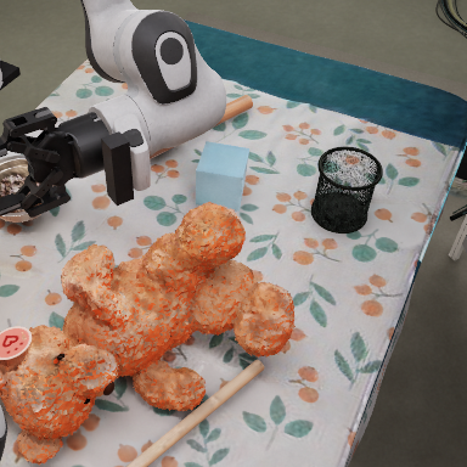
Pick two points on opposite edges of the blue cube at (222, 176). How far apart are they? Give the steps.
Physical size ~ 7.2 cm
Opposite edges: (196, 172), (244, 180)
Size in pixels = sqrt((244 - 196)**2 + (180 - 172)**2) = 49 px
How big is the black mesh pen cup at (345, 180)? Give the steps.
Physical size ~ 12.7 cm
Opposite edges: (328, 230), (357, 148)
Size in pixels = sqrt((357 - 328)**2 + (230 - 148)**2) = 87 px
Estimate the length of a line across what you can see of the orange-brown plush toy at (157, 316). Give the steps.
Physical size ~ 32.0 cm
Opposite edges: (8, 412), (241, 263)
Size in pixels = sqrt((241 - 8)**2 + (412 - 263)**2) = 277 px
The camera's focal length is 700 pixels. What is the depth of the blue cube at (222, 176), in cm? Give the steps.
Depth = focal length * physical size / size in pixels = 700 * 7.2 / 49 = 102.9 cm
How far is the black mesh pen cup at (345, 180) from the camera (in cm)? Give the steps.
Depth = focal length * physical size / size in pixels = 700 * 12.7 / 87 = 102.2 cm
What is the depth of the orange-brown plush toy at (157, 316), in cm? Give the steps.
Depth = focal length * physical size / size in pixels = 700 * 32.0 / 277 = 80.9 cm
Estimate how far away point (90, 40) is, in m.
0.954
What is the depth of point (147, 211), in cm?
108.3
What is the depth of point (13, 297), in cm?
97.6
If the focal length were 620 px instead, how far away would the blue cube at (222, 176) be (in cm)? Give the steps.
Depth = focal length * physical size / size in pixels = 620 * 7.2 / 49 = 91.1 cm
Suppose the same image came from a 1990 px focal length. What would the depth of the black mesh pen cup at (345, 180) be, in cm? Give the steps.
Depth = focal length * physical size / size in pixels = 1990 * 12.7 / 87 = 290.5 cm
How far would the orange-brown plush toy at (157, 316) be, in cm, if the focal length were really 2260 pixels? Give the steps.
Depth = focal length * physical size / size in pixels = 2260 * 32.0 / 277 = 261.1 cm
